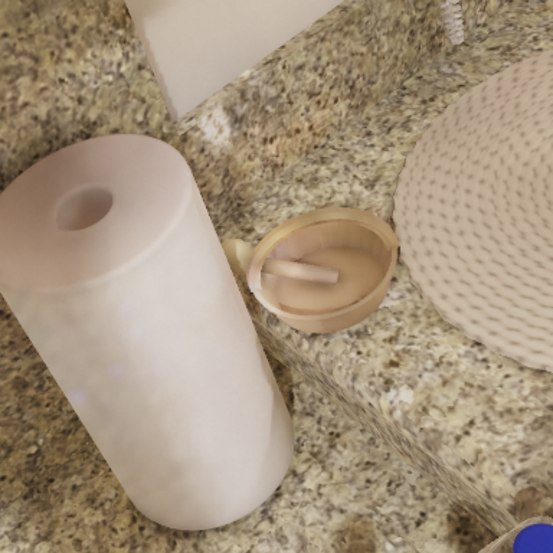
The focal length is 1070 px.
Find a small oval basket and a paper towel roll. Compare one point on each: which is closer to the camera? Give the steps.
Small oval basket: pixel (330, 244), depth ≈ 84.7 cm
Paper towel roll: pixel (198, 365), depth ≈ 72.7 cm
Comparison: 72.7 < 84.7
Closer to the camera: paper towel roll
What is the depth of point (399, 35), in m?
0.939
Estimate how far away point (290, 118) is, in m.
0.909
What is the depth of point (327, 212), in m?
0.767
